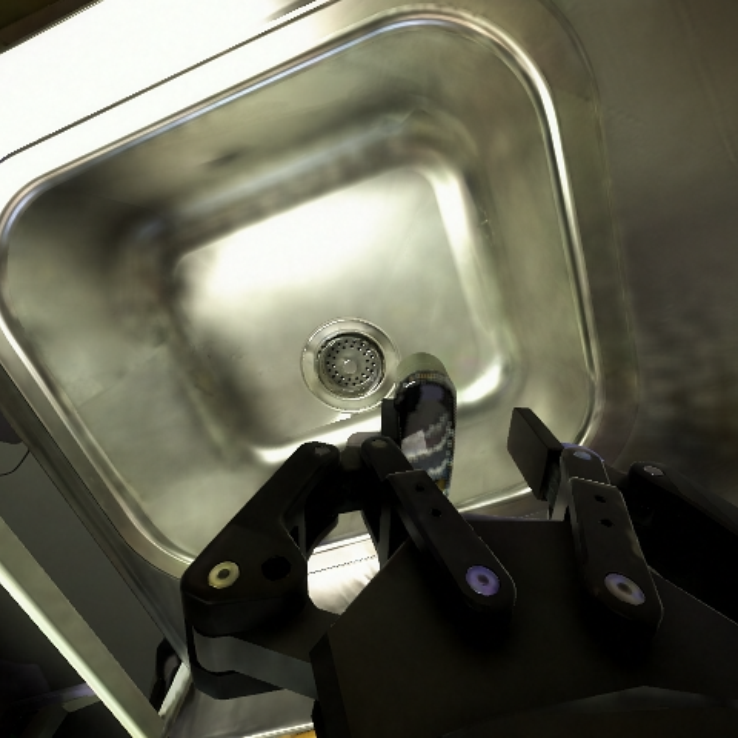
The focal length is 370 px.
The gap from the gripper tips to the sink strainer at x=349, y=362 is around 292 mm.
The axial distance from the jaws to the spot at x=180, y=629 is 110 mm.
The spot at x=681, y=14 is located 272 mm from the end effector's fingertips.
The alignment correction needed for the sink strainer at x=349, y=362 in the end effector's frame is 76 mm left and 57 mm down.
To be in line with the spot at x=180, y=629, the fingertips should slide 237 mm left.
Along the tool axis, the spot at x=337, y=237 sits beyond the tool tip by 262 mm.
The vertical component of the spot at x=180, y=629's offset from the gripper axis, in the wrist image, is 293 mm down.
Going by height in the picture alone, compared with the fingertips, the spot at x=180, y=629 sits lower.
